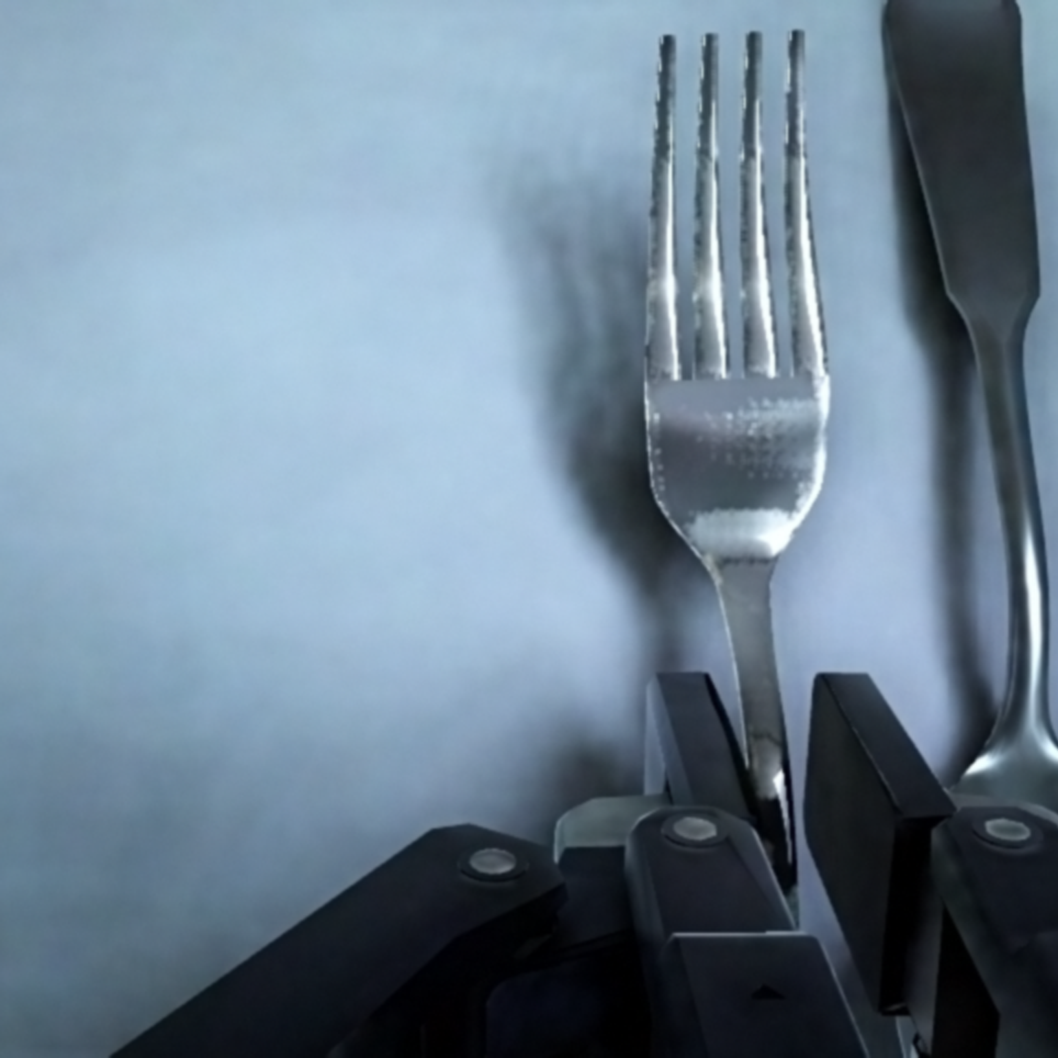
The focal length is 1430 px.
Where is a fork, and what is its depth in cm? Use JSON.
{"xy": [766, 460], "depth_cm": 17.9}
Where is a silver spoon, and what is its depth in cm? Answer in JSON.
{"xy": [976, 151], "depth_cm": 20.8}
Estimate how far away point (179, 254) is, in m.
0.210
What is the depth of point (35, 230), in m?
0.211
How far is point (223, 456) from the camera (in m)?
0.201
